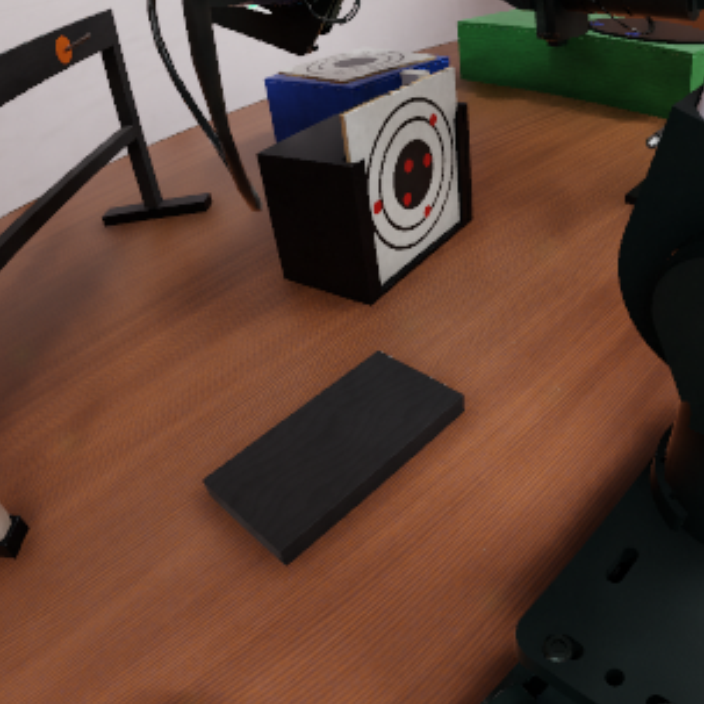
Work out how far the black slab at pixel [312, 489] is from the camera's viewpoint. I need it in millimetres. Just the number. 270
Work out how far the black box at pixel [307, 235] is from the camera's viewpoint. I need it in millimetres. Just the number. 395
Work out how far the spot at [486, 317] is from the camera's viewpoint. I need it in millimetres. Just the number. 371
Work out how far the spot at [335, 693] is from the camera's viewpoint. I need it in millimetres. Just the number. 205
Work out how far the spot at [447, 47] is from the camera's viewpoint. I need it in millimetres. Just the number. 1032
